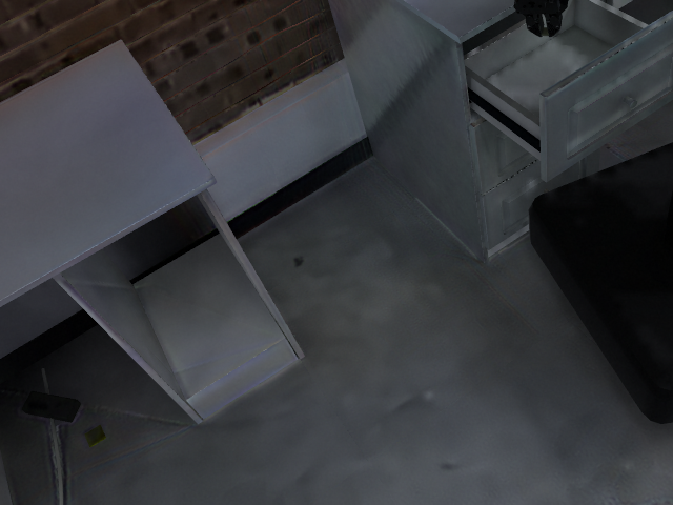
camera range to the open white drawer seen at [613, 64]	1.23 metres
point [40, 80] to the open white drawer seen at [613, 64] dist	1.28 metres
point [139, 5]–point [54, 348] distance	1.06 metres
